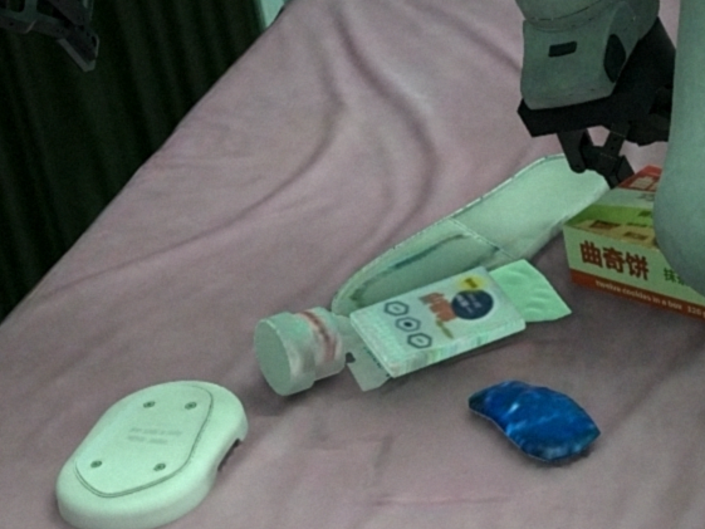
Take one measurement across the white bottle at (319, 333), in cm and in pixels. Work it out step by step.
Physical span ≈ 4.8 cm
Edge pixels: (312, 309), (333, 374)
Apparent span = √((333 - 312)² + (374 - 309)²) = 68 px
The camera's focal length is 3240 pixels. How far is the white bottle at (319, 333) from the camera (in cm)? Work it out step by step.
Distance = focal length × physical span / apparent span = 3240 × 4.8 / 68 = 228.7 cm
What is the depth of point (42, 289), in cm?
246.7
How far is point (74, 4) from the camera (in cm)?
192.1
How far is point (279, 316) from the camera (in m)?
2.25
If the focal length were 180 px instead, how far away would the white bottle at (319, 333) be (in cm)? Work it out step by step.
Distance = focal length × physical span / apparent span = 180 × 4.8 / 68 = 12.7 cm
